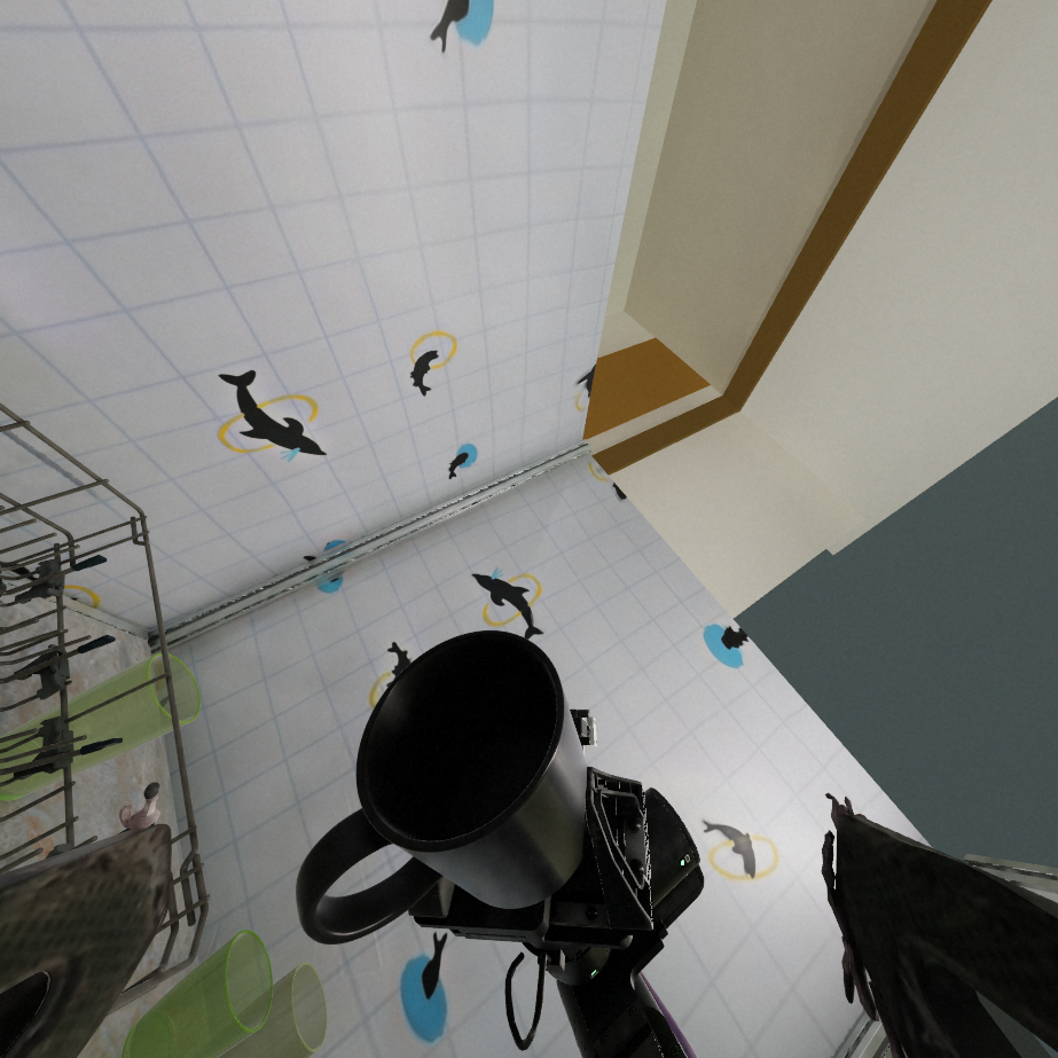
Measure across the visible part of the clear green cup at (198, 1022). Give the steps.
Actual size ≈ 7.9 cm
Opposite edges: (171, 988), (223, 1053)
Size in pixels = sqrt((223 - 171)^2 + (1053 - 988)^2) = 83 px
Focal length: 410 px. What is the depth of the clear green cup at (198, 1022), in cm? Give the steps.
Depth = focal length * actual size / size in pixels = 410 * 7.9 / 83 = 39.0 cm
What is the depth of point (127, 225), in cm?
37.4
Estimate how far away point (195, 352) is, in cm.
47.2
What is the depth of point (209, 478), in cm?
58.9
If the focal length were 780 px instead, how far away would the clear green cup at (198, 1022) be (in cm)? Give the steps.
Depth = focal length * actual size / size in pixels = 780 * 7.9 / 83 = 74.2 cm
